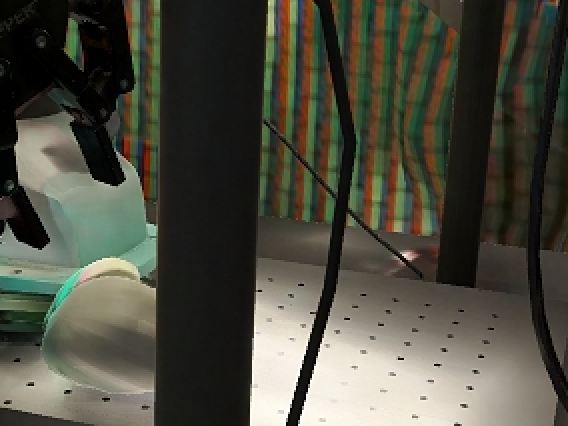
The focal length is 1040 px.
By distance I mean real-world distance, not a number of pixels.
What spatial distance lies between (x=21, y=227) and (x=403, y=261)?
42.9cm

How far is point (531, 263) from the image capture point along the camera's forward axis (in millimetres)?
506

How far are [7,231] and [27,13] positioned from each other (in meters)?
0.249

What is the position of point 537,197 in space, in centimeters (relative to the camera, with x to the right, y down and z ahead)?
(12.3, -0.8, 49.8)

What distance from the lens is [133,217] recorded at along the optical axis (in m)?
0.742

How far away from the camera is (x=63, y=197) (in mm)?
690

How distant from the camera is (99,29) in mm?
540

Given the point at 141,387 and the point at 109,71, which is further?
the point at 141,387

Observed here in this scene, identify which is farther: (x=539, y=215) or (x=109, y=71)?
(x=109, y=71)

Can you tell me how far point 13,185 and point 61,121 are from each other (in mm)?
239

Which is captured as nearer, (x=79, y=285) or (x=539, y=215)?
(x=539, y=215)

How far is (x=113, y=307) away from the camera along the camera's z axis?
1.835ft

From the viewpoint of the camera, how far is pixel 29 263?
2.312ft

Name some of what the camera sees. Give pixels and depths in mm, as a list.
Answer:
- light grey rounded gadget (101,299): 567 mm

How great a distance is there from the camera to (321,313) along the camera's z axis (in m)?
0.371

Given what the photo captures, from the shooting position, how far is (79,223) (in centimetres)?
69.5

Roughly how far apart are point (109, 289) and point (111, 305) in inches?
0.55

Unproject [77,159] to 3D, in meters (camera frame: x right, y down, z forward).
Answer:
(-0.142, -0.037, 0.715)
